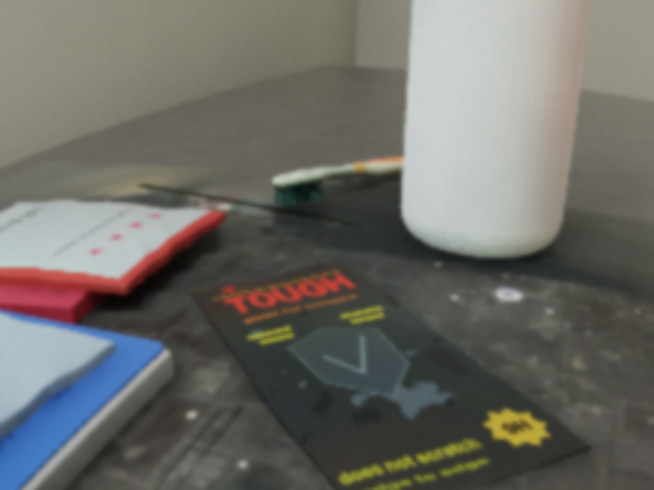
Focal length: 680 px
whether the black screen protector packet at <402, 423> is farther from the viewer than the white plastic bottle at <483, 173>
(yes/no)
No.

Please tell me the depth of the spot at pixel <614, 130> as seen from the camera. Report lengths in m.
0.647 meters.

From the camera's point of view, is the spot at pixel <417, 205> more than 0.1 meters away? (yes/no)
Yes.

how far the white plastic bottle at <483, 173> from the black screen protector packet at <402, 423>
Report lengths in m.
0.131 meters.

